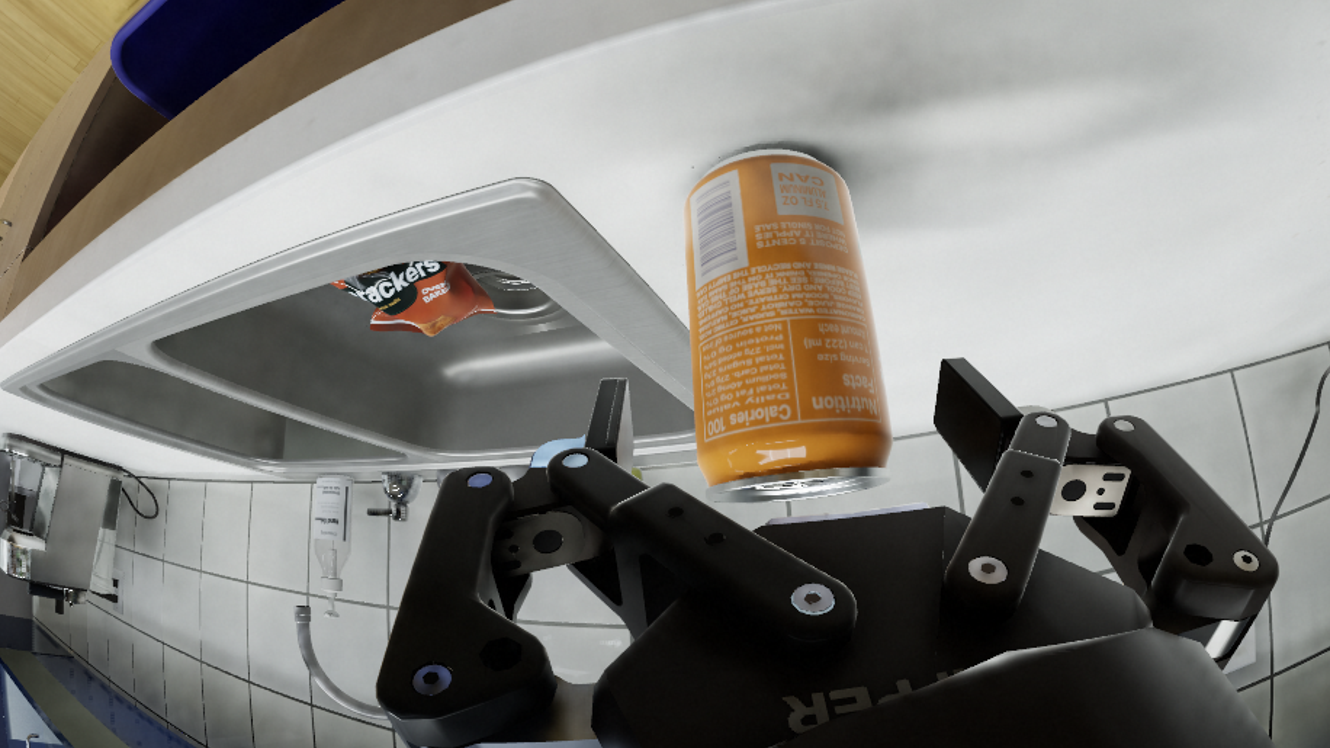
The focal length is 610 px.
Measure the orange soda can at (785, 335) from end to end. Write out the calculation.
True span ≈ 11.3 cm
Edges: (770, 149), (799, 499)
Apparent span = √((799 - 770)² + (499 - 149)²) = 351 px
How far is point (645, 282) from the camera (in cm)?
27.5
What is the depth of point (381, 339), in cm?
61.3
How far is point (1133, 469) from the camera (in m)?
0.099
